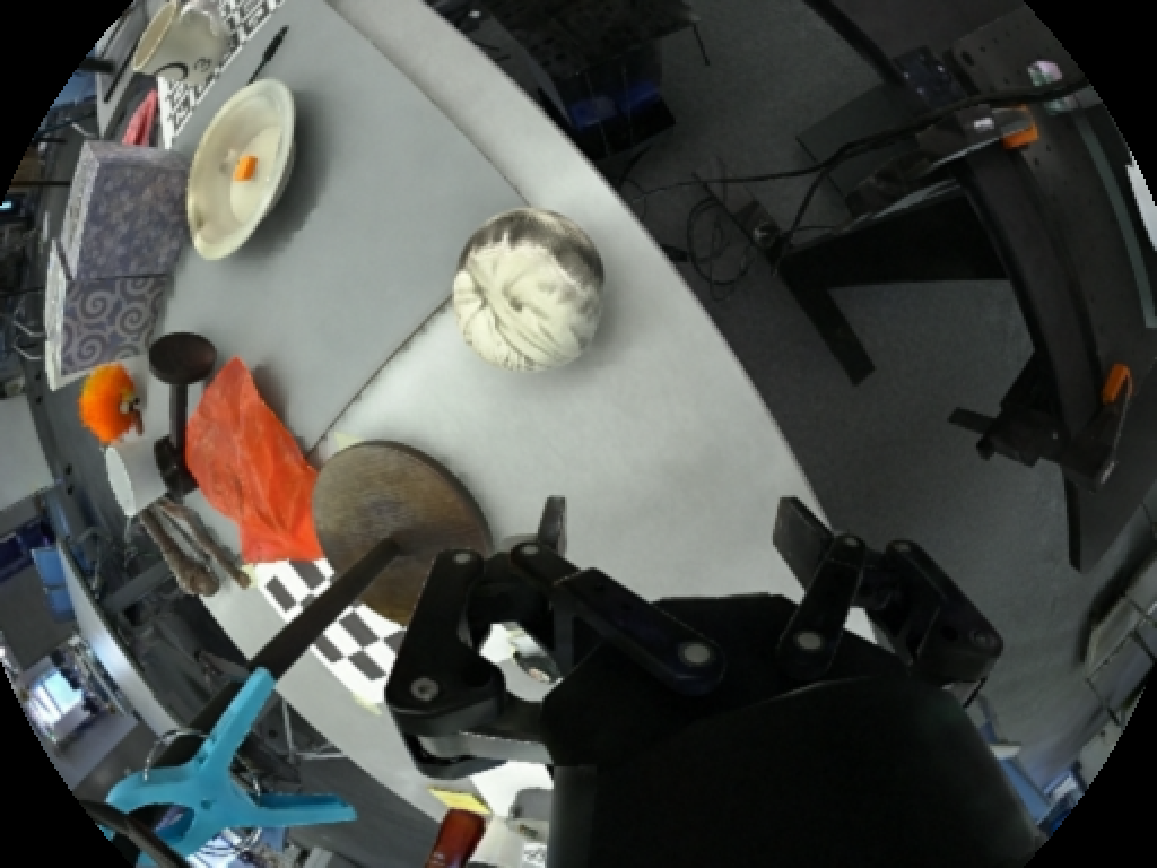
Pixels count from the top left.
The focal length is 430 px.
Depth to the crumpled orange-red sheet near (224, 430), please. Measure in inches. 11.3
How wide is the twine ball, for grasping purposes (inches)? 3.0
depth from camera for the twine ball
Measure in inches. 7.3
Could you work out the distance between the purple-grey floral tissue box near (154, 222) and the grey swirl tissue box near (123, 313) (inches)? 4.4
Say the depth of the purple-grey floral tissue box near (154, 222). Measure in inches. 8.9
